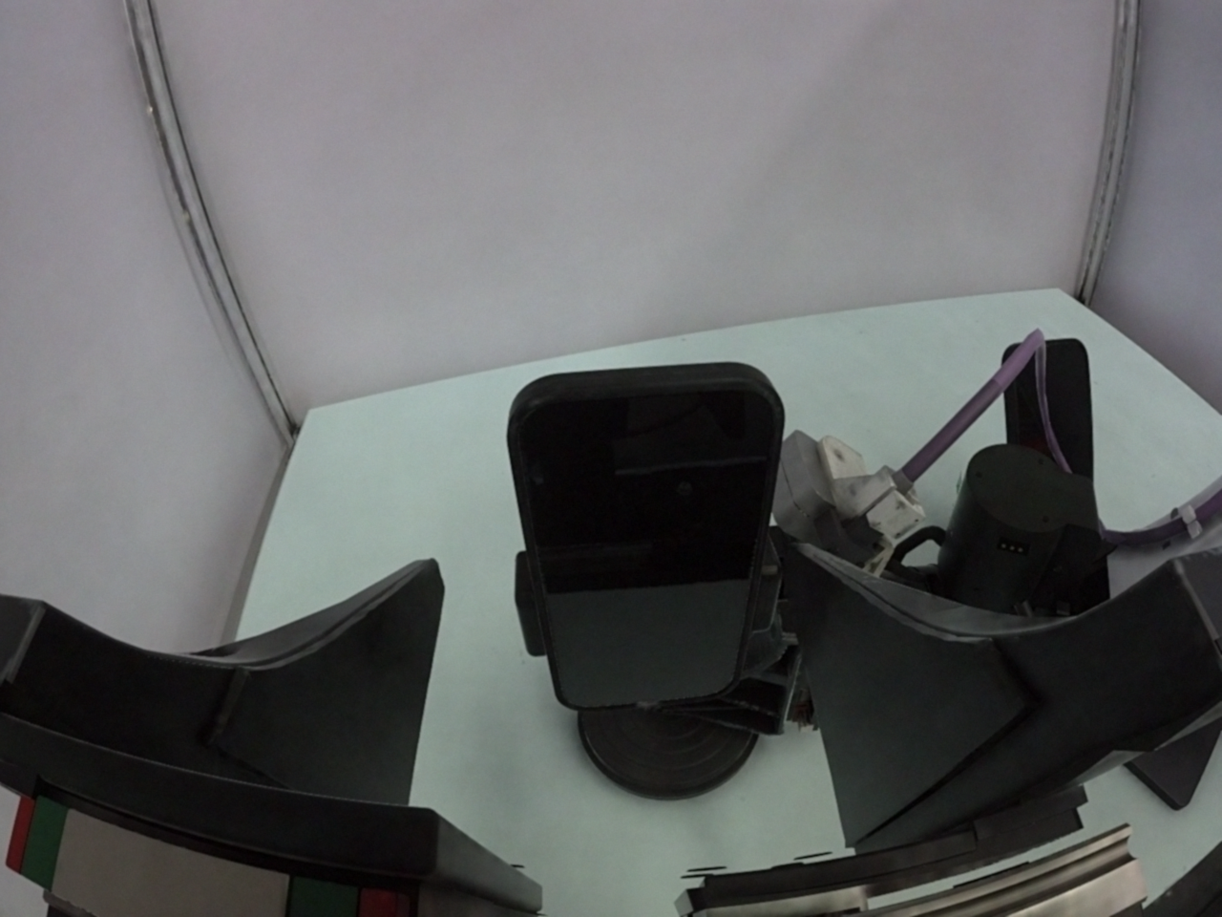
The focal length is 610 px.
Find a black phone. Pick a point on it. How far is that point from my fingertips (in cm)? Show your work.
Where the fingertips would meet: at (608, 549), depth ≈ 14.3 cm
Black phone: at (670, 549), depth ≈ 18.8 cm
Forward = object depth − fingertip depth = 18.8 − 14.3 = 4.5 cm
Right of the fingertips ≈ 1.9 cm
Down from the fingertips ≈ 0.7 cm
Total distance = √(forward² + right² + down²) = √(4.5² + 1.9² + 0.7²) = 4.9 cm
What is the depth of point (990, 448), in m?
0.245
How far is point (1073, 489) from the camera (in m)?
0.217
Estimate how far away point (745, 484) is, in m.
0.175
